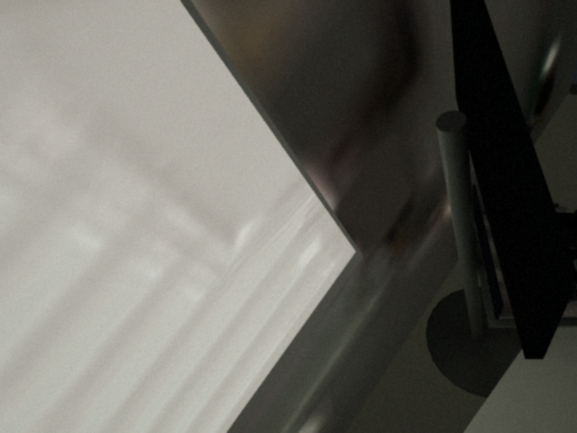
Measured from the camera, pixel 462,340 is 1.64 metres away.
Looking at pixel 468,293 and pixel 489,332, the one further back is pixel 489,332.
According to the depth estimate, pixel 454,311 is 1.71 metres from the camera.
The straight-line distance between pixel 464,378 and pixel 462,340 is 0.16 metres.
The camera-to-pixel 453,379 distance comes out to 1.58 metres.
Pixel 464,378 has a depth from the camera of 1.56 metres.
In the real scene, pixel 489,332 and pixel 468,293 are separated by 0.69 metres, point to point.
